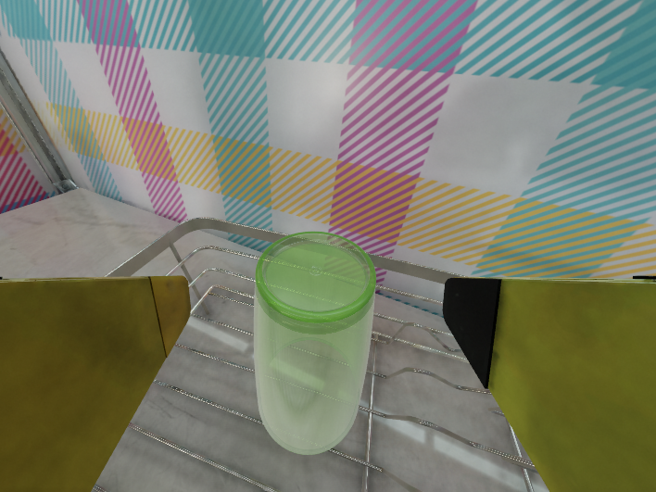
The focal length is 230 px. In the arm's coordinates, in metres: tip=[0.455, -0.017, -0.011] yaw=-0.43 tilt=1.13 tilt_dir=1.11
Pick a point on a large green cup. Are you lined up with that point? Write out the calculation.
Large green cup: pixel (293, 313)
Going straight down, the gripper lands at: (309, 375)
Error right in the image ≈ -0.009 m
Error up in the image ≈ 0.007 m
Image right, in the arm's axes = (cos(yaw), sin(yaw)) = (cos(-0.43), sin(-0.43)) = (0.909, -0.417)
Image up, in the arm's axes = (-sin(yaw), cos(yaw)) = (0.417, 0.909)
Move = error right × image right + error up × image up = -0.009 × (0.909, -0.417) + 0.007 × (0.417, 0.909) = (-0.005, 0.010) m
Target = tip + move = (0.455, -0.017) + (-0.005, 0.010) = (0.450, -0.007) m
Length of the move = √((-0.005)² + 0.010²) = 0.011 m
Lined up (within 0.02 m)? 0.011 < 0.02, so yes
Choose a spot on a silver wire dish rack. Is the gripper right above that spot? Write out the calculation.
Silver wire dish rack: pixel (520, 459)
Going straight down, the gripper lands at: (309, 375)
Error right in the image ≈ 0.115 m
Error up in the image ≈ -0.019 m
Image right, in the arm's axes = (cos(yaw), sin(yaw)) = (cos(-0.43), sin(-0.43)) = (0.909, -0.417)
Image up, in the arm's axes = (-sin(yaw), cos(yaw)) = (0.417, 0.909)
Move = error right × image right + error up × image up = 0.115 × (0.909, -0.417) + (-0.019) × (0.417, 0.909) = (0.097, -0.065) m
Target = tip + move = (0.455, -0.017) + (0.097, -0.065) = (0.552, -0.082) m
Length of the move = √(0.097² + (-0.065)²) = 0.117 m
Lined up (within 0.02 m)? 0.117 ≥ 0.02, so no
